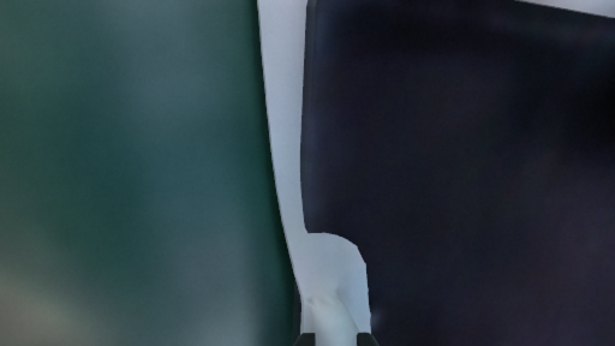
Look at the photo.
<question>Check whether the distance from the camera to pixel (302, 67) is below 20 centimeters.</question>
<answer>yes</answer>
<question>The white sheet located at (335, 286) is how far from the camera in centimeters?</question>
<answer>~11.0 centimeters</answer>
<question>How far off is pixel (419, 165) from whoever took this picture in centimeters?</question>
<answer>~11.8 centimeters</answer>
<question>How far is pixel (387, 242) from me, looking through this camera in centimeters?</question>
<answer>~12.1 centimeters</answer>
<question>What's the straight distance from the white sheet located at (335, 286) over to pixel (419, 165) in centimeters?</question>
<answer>~3.4 centimeters</answer>
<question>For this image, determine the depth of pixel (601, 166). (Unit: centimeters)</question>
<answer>~13.9 centimeters</answer>
